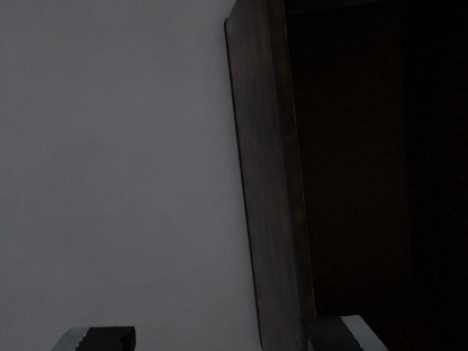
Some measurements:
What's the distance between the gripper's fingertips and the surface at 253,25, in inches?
4.6 inches.
